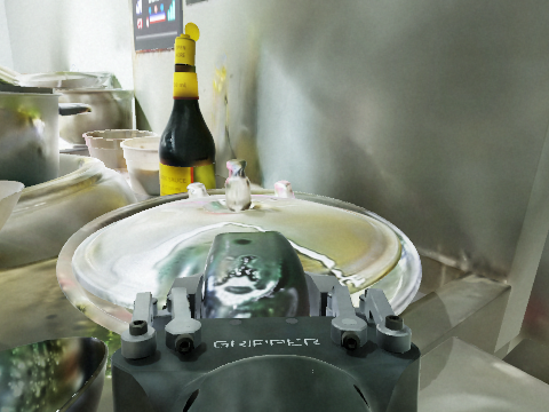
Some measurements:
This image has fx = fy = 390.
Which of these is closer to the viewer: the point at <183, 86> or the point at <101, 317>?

The point at <101, 317> is closest.

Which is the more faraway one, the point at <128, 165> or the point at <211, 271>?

the point at <128, 165>

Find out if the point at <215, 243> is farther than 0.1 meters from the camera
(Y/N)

Y.

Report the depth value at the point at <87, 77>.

1.133 meters or so.

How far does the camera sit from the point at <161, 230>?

0.297 meters from the camera.

